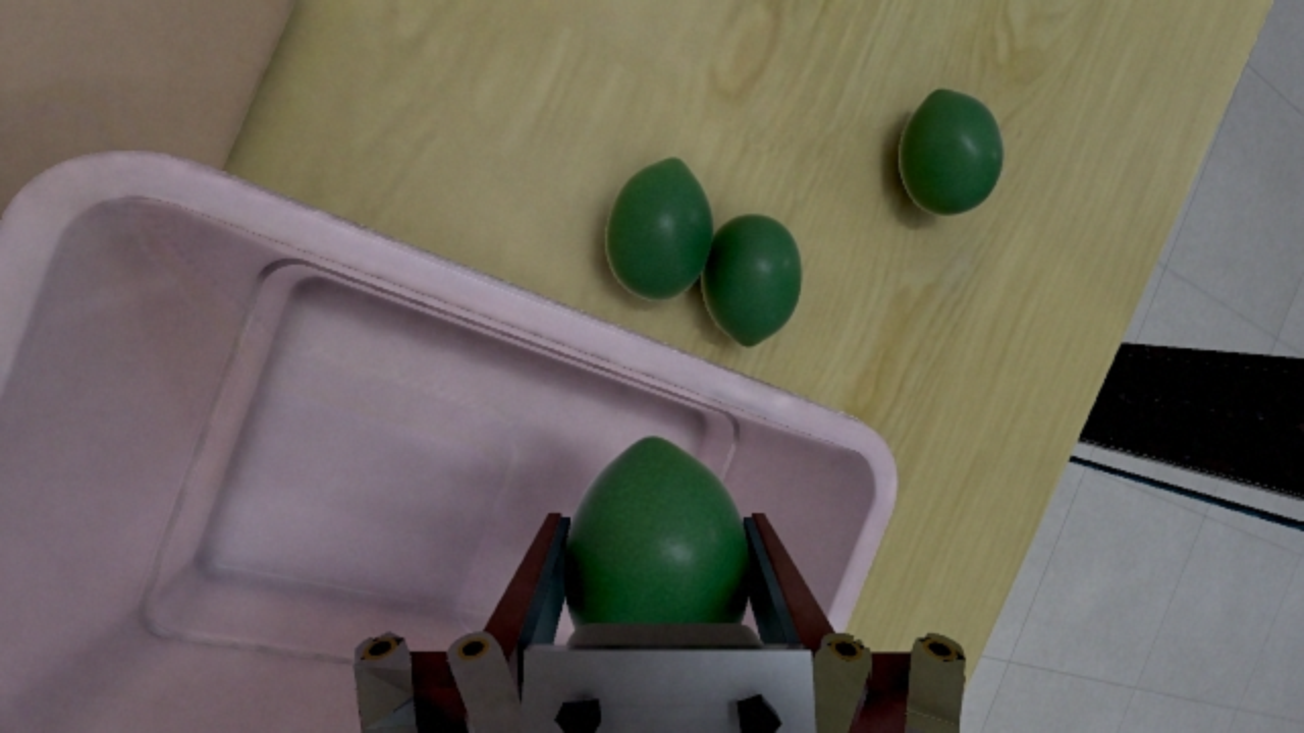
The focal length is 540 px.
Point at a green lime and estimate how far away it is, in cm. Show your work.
Pixel: (750, 312)
Edge pixels: (733, 339), (771, 217)
Span in pixels = √((771 − 733)² + (339 − 217)²) = 128 px
True span ≈ 6.9 cm
Distance = focal length × true span ÷ span in pixels = 540 × 6.9 ÷ 128 = 29.1 cm
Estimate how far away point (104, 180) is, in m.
0.132
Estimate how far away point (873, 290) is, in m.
0.368
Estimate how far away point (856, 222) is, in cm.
35.8
